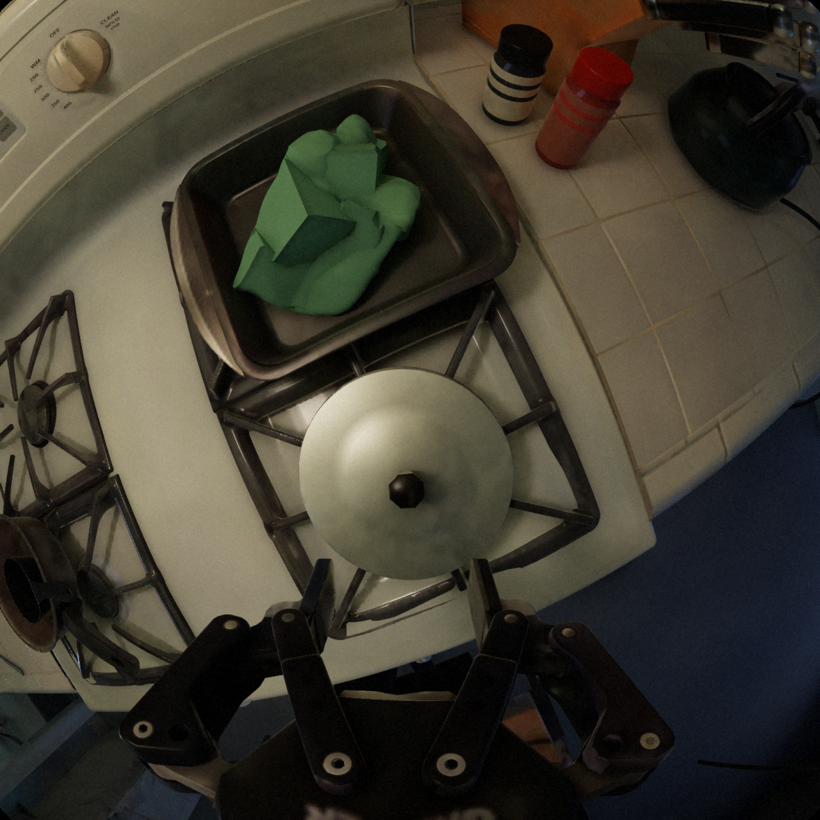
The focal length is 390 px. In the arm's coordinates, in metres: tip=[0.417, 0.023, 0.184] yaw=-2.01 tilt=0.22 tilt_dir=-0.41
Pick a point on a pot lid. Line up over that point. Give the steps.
Pot lid: pixel (404, 466)
Going straight down, the gripper lands at: (407, 510)
Offset right in the picture ≈ -0.001 m
Offset up in the picture ≈ 0.031 m
Picture right, in the arm's axes = (cos(yaw), sin(yaw)) = (cos(-2.01), sin(-2.01)) = (-0.425, -0.905)
Picture up, in the arm's axes = (-sin(yaw), cos(yaw)) = (0.905, -0.425)
Move = offset right × picture right + offset up × picture up = -0.001 × (-0.425, -0.905) + 0.031 × (0.905, -0.425) = (0.028, -0.012) m
Target = tip + move = (0.417, 0.023) + (0.028, -0.012) = (0.445, 0.011) m
Distance to move = √(0.028² + (-0.012)²) = 0.030 m
Lined up before moving (within 0.02 m)? 0.030 ≥ 0.02, so no
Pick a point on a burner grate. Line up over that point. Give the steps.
Burner grate: pixel (492, 300)
Going straight down, the gripper lands at: (407, 510)
Offset right in the picture ≈ 0.067 m
Offset up in the picture ≈ 0.158 m
Picture right, in the arm's axes = (cos(yaw), sin(yaw)) = (cos(-2.01), sin(-2.01)) = (-0.425, -0.905)
Picture up, in the arm's axes = (-sin(yaw), cos(yaw)) = (0.905, -0.425)
Move = offset right × picture right + offset up × picture up = 0.067 × (-0.425, -0.905) + 0.158 × (0.905, -0.425) = (0.115, -0.128) m
Target = tip + move = (0.417, 0.023) + (0.115, -0.128) = (0.532, -0.105) m
Distance to move = √(0.115² + (-0.128)²) = 0.172 m
Lined up before moving (within 0.02 m)? 0.172 ≥ 0.02, so no
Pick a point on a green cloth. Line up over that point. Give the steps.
Green cloth: pixel (325, 234)
Going straight down, the gripper lands at: (407, 510)
Offset right in the picture ≈ -0.052 m
Offset up in the picture ≈ 0.182 m
Picture right, in the arm's axes = (cos(yaw), sin(yaw)) = (cos(-2.01), sin(-2.01)) = (-0.425, -0.905)
Picture up, in the arm's axes = (-sin(yaw), cos(yaw)) = (0.905, -0.425)
Move = offset right × picture right + offset up × picture up = -0.052 × (-0.425, -0.905) + 0.182 × (0.905, -0.425) = (0.187, -0.030) m
Target = tip + move = (0.417, 0.023) + (0.187, -0.030) = (0.604, -0.007) m
Distance to move = √(0.187² + (-0.030)²) = 0.189 m
Lined up before moving (within 0.02 m)? 0.189 ≥ 0.02, so no
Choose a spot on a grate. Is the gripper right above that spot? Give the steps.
Grate: pixel (92, 472)
Going straight down, the gripper lands at: (407, 510)
Offset right in the picture ≈ -0.330 m
Offset up in the picture ≈ 0.003 m
Picture right, in the arm's axes = (cos(yaw), sin(yaw)) = (cos(-2.01), sin(-2.01)) = (-0.425, -0.905)
Picture up, in the arm's axes = (-sin(yaw), cos(yaw)) = (0.905, -0.425)
Move = offset right × picture right + offset up × picture up = -0.330 × (-0.425, -0.905) + 0.003 × (0.905, -0.425) = (0.143, 0.297) m
Target = tip + move = (0.417, 0.023) + (0.143, 0.297) = (0.560, 0.320) m
Distance to move = √(0.143² + 0.297²) = 0.330 m
Lined up (within 0.02 m)? 0.330 ≥ 0.02, so no
